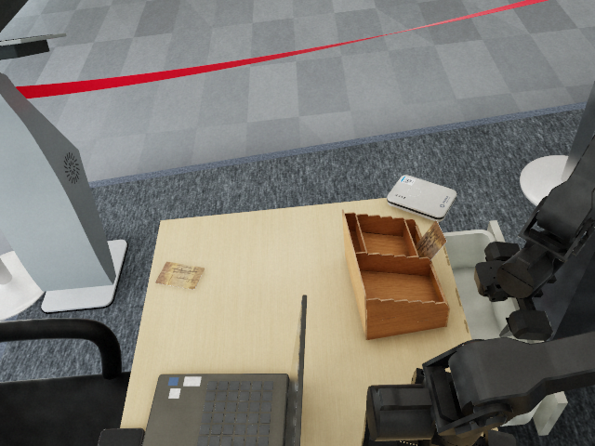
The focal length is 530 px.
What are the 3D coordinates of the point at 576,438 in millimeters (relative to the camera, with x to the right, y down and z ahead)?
(754, 581, 1431)

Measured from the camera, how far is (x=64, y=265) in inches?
69.73

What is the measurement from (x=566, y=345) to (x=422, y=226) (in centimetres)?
56.5

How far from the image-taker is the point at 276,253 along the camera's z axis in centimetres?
105.4

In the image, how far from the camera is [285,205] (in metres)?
2.145

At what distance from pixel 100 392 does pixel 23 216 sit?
748mm

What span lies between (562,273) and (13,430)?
4.191 feet

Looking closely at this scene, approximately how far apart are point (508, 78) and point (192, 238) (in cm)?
205.0

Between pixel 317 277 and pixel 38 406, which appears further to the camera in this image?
pixel 38 406

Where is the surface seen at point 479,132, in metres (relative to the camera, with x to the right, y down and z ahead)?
(0.794, -0.396, 2.316)

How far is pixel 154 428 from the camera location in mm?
821

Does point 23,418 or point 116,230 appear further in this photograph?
point 116,230

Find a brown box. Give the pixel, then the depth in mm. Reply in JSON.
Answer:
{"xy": [394, 271], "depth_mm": 927}

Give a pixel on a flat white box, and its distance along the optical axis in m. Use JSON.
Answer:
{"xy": [404, 190], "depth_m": 1.101}

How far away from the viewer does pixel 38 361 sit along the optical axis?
178.1 centimetres

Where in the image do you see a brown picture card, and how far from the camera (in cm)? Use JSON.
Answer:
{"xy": [425, 248], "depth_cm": 94.3}

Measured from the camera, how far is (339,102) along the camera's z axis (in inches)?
101.86

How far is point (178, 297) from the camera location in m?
1.007

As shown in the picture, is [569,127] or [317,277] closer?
[317,277]

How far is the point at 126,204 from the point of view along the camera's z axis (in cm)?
225.5
